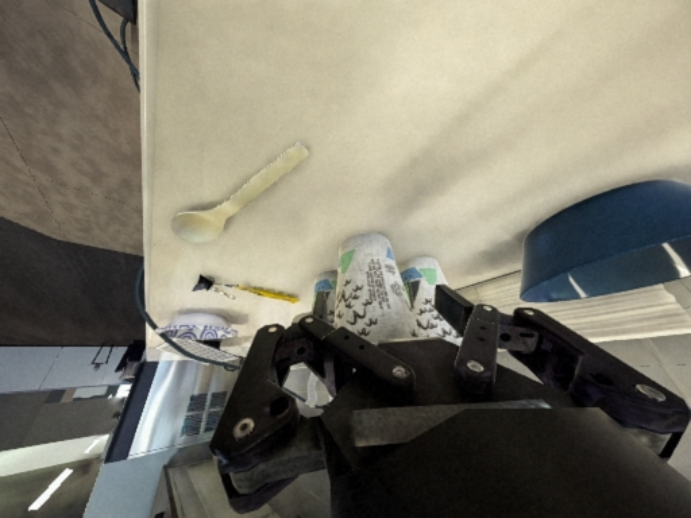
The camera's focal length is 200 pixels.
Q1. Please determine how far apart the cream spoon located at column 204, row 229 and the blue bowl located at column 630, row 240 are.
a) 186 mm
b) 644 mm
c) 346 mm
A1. c

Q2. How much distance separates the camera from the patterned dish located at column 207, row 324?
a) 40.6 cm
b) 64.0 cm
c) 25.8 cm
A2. a

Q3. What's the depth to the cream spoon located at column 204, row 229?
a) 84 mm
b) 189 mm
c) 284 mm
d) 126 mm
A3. b

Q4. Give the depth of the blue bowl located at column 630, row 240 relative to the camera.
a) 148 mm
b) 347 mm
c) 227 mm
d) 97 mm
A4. a

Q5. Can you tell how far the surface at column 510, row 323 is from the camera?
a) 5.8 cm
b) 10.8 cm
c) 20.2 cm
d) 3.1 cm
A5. b

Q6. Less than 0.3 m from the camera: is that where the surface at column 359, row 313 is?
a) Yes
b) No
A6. a

